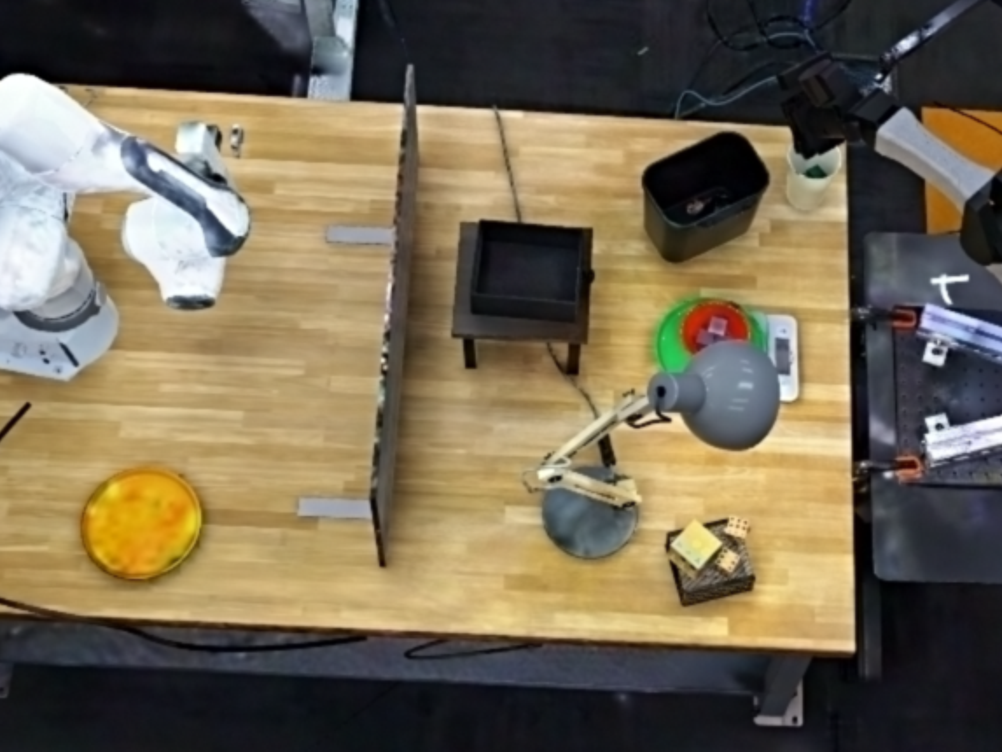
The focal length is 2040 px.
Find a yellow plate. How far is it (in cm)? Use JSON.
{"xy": [137, 539], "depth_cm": 302.9}
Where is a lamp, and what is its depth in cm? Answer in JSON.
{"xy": [593, 525], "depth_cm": 309.2}
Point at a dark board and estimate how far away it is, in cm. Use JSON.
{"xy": [380, 490], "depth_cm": 286.4}
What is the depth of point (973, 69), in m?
4.407
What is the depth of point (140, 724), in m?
3.631
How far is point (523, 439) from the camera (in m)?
3.163
